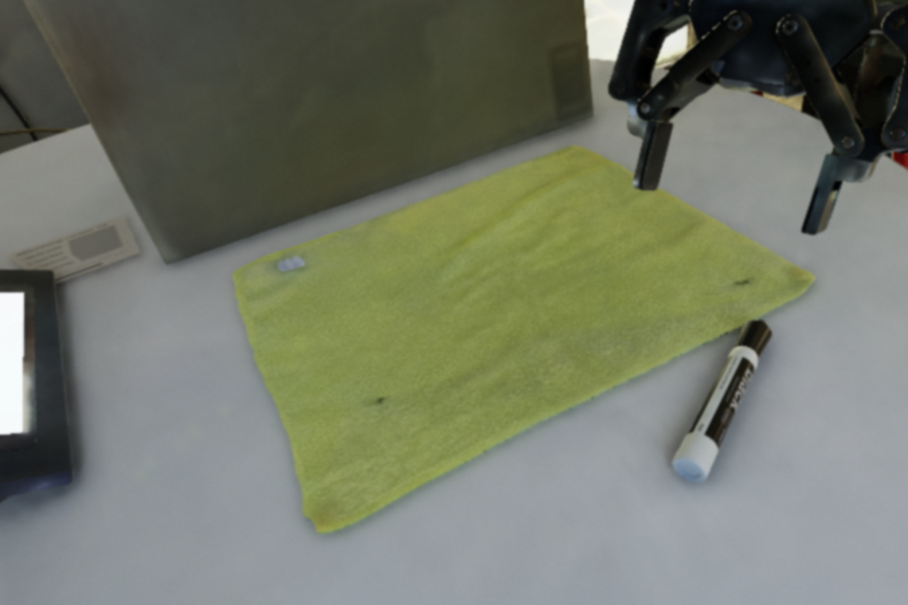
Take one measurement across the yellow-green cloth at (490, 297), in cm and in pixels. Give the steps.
True span: about 36.0 cm
Edge pixels: (276, 406), (682, 200)
Span in pixels = sqrt((682 - 276)^2 + (406 - 200)^2) = 455 px
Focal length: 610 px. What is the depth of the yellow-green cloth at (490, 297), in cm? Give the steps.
Depth = focal length * true span / span in pixels = 610 * 36.0 / 455 = 48.3 cm
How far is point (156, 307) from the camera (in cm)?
53.3
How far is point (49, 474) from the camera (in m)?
0.37
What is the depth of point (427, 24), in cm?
57.0
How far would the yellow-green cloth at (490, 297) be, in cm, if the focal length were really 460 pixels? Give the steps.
Depth = focal length * true span / span in pixels = 460 * 36.0 / 455 = 36.4 cm
